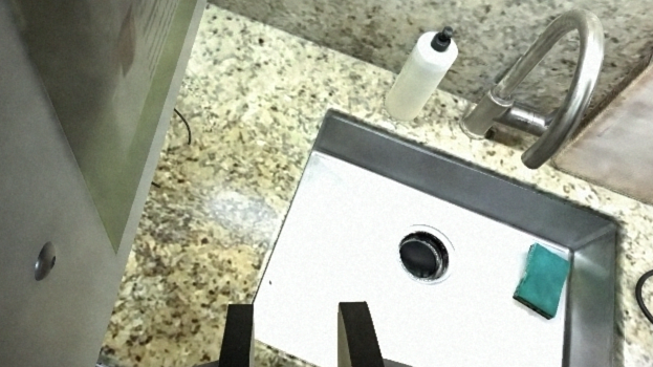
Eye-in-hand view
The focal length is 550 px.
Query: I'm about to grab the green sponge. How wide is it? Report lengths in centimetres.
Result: 7.1 centimetres
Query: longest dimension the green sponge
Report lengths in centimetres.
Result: 11.4 centimetres
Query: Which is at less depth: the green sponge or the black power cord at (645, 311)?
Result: the black power cord
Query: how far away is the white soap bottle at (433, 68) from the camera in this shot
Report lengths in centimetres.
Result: 81.4 centimetres
